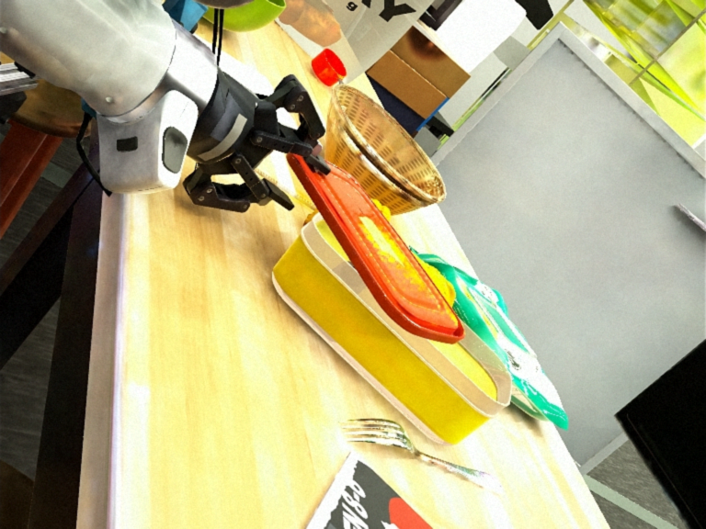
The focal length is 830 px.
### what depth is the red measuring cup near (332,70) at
Roughly 146.1 centimetres

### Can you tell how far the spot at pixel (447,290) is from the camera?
Roughly 92.0 centimetres

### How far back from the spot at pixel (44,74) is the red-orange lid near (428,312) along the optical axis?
Roughly 15.2 centimetres

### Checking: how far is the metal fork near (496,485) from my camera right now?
Roughly 75.0 centimetres

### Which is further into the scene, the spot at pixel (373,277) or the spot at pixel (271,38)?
The spot at pixel (271,38)

